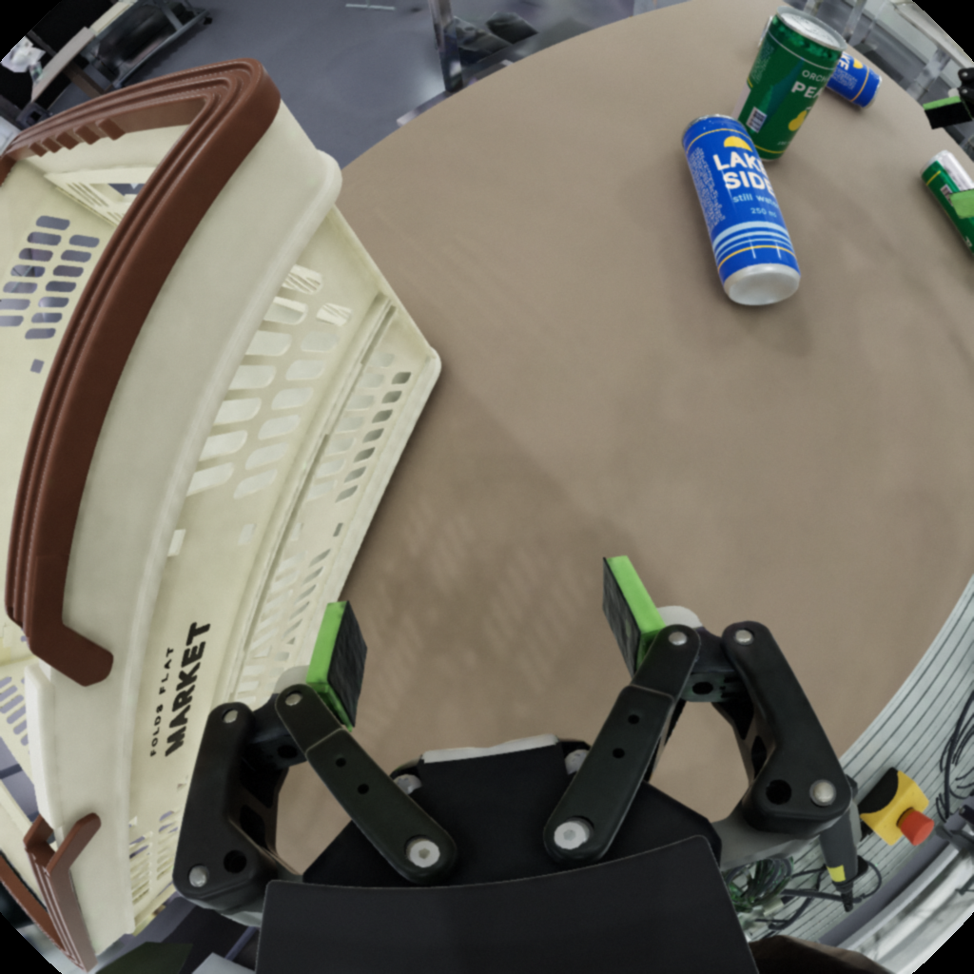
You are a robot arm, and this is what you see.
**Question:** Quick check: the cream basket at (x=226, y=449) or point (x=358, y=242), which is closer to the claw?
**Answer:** point (x=358, y=242)

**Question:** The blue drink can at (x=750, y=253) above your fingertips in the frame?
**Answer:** yes

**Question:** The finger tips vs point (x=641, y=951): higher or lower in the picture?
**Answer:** higher

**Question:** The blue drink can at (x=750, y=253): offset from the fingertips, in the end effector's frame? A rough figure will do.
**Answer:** right by 16 cm, then up by 14 cm, then forward by 9 cm

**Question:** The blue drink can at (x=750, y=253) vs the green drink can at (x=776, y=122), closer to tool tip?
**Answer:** the blue drink can

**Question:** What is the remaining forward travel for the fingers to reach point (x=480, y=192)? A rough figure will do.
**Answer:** about 20 cm

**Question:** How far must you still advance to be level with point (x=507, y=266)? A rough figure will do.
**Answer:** about 16 cm

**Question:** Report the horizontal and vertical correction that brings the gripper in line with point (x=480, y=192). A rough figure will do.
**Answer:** right by 2 cm, then up by 18 cm

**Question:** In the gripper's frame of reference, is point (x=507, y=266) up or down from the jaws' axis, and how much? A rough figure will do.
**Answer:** up by 12 cm

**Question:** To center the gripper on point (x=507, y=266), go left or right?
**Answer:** right

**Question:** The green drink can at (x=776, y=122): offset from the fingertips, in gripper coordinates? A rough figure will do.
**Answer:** right by 23 cm, then up by 26 cm, then forward by 14 cm

